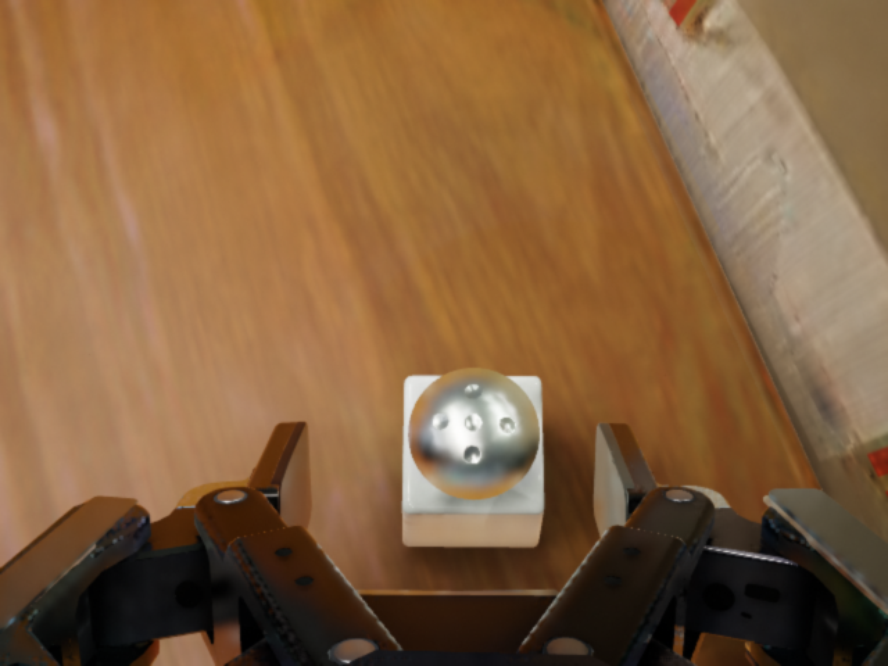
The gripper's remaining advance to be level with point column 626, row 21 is 14 cm.
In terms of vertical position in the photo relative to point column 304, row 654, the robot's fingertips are further up.
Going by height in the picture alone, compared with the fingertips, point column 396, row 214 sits higher.
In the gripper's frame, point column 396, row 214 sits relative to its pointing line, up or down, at 4 cm up.
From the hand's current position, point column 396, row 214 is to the left.
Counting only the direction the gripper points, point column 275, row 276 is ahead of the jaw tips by 7 cm.
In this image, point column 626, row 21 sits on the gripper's right.
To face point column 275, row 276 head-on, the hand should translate 5 cm to the left and 3 cm up.
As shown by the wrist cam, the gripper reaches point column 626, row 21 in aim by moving up.
